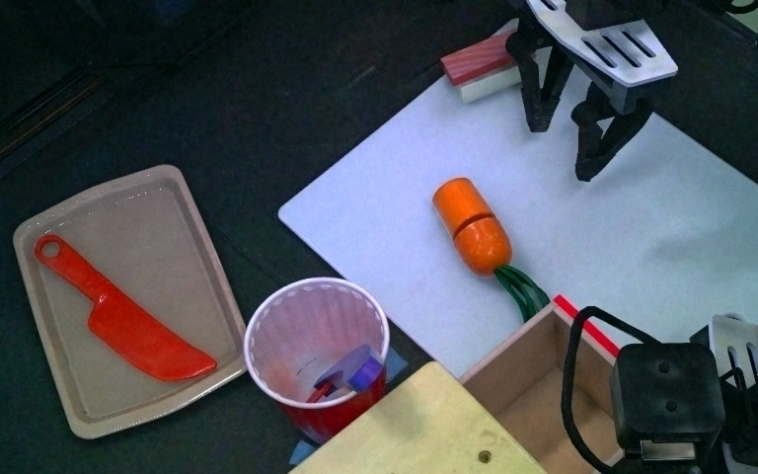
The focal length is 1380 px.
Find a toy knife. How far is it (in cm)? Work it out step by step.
Position in the image: (142, 330)
Opposite edges: (99, 338), (130, 299)
Apparent size = sqrt((130 - 99)^2 + (338 - 299)^2) = 50 px
True size ≈ 3.9 cm
Distance = focal length * true size / apparent size = 1380 * 3.9 / 50 = 107.6 cm
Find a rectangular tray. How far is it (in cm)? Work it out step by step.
Position in the image: (105, 389)
Opposite edges: (38, 332), (222, 269)
Apparent size = sqrt((222 - 38)^2 + (332 - 269)^2) = 194 px
True size ≈ 15.3 cm
Distance = focal length * true size / apparent size = 1380 * 15.3 / 194 = 108.8 cm
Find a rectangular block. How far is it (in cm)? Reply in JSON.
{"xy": [482, 57], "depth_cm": 113.5}
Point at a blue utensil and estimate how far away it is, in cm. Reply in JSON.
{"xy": [350, 369], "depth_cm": 88.3}
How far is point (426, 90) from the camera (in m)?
1.170
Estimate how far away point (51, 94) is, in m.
1.216
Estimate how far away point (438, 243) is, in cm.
108.6
